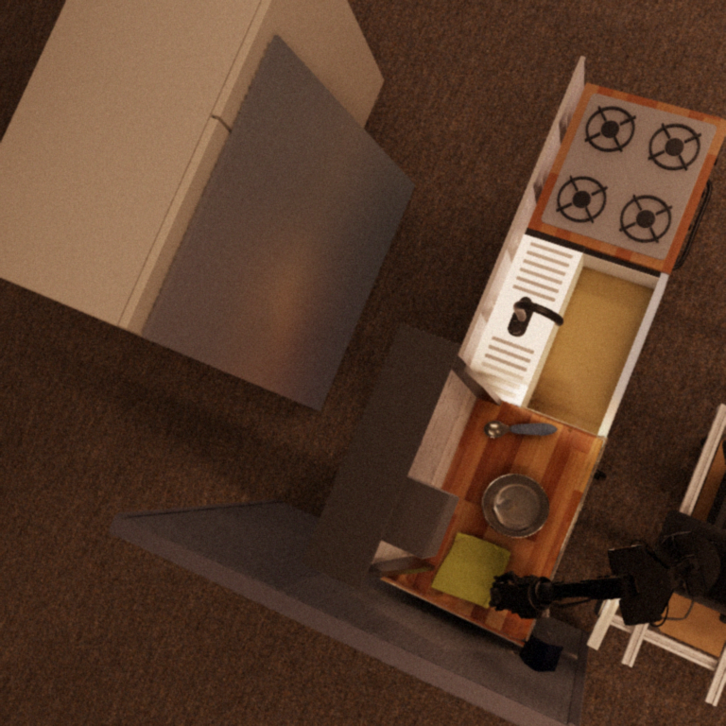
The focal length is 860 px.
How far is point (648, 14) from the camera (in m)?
2.25
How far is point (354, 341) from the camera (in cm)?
228.9
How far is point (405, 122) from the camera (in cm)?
236.5
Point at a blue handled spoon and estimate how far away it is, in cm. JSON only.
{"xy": [534, 428], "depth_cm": 159.2}
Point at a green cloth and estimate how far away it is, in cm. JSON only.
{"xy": [465, 582], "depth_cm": 158.3}
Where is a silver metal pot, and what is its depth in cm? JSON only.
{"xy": [509, 510], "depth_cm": 159.5}
